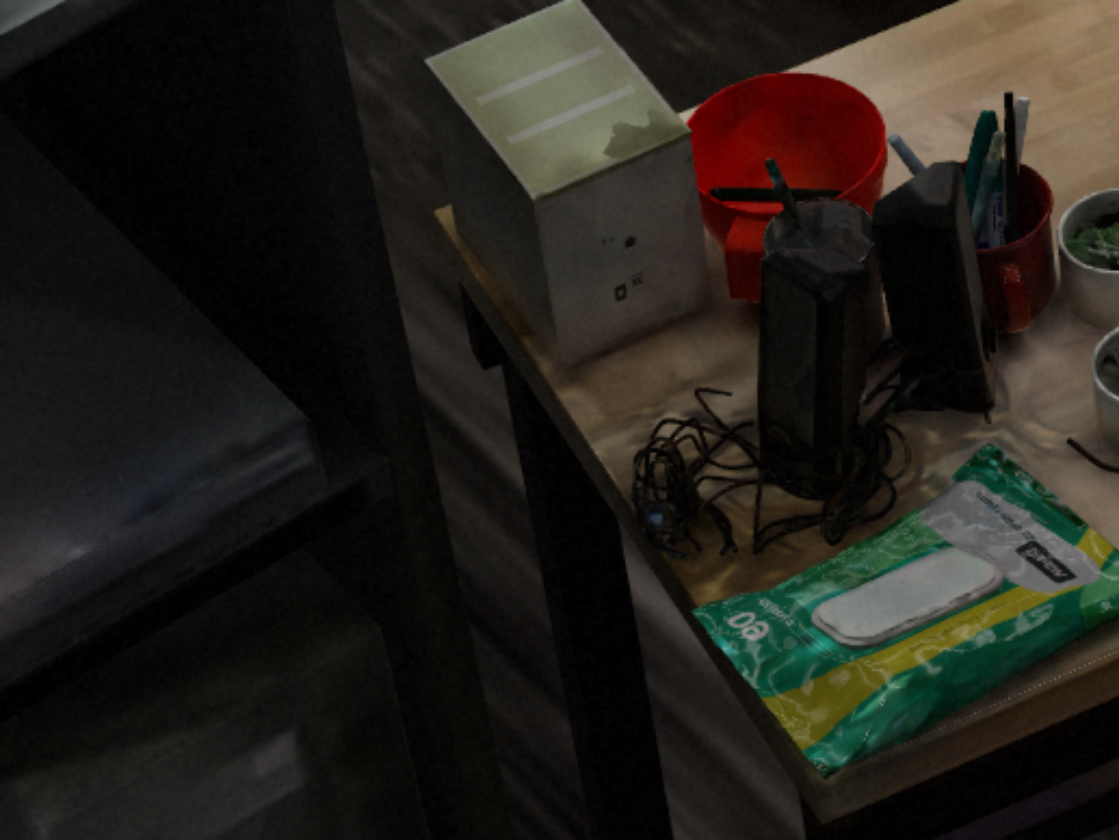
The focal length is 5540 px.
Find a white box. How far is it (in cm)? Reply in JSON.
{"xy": [546, 139], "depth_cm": 355.1}
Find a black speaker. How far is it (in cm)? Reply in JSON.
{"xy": [791, 442], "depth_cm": 349.4}
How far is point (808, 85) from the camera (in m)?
3.68
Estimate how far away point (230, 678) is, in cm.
299.2
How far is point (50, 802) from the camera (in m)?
2.94
